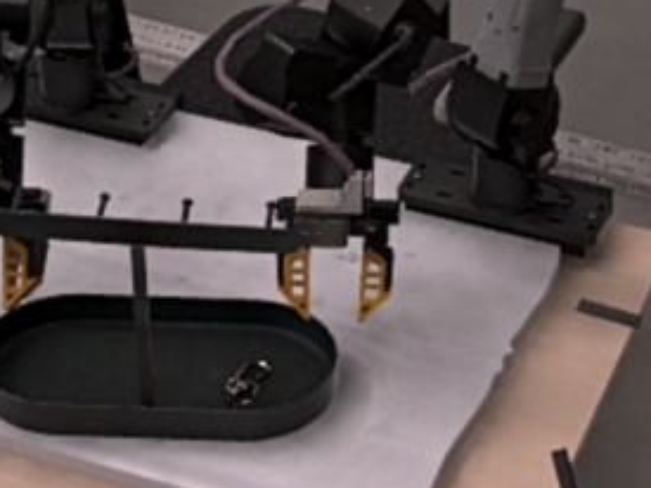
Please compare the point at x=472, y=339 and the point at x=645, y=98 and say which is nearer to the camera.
point at x=472, y=339
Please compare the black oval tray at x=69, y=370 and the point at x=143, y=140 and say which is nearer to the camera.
black oval tray at x=69, y=370
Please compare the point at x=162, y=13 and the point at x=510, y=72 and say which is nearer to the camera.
point at x=510, y=72
